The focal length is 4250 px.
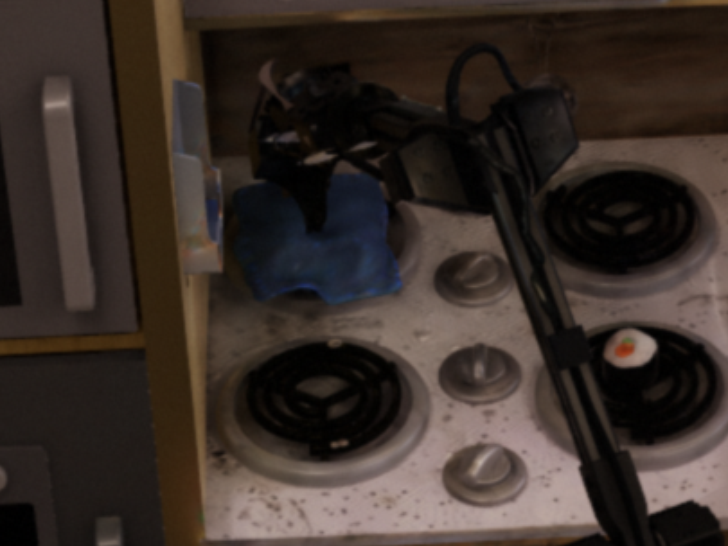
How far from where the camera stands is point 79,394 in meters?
2.61

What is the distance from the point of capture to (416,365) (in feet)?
9.21

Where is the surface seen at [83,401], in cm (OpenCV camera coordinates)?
(-17.2, 7.9, 261.1)

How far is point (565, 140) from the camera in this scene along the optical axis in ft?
8.00

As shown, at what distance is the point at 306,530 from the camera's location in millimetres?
2694

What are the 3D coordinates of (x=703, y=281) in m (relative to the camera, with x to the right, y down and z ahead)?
(0.229, 0.005, 2.857)

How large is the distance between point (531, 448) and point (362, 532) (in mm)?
131

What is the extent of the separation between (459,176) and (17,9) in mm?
268

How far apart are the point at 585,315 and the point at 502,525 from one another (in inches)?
8.11

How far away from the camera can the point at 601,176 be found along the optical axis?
291.4 cm

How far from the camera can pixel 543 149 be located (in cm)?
243.5

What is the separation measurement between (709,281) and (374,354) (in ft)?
0.79

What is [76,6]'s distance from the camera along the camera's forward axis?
2.41 m

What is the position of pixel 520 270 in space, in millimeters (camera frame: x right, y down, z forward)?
(88, -2, 2402)

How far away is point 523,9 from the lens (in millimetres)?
2703

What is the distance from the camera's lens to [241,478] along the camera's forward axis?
107.58 inches
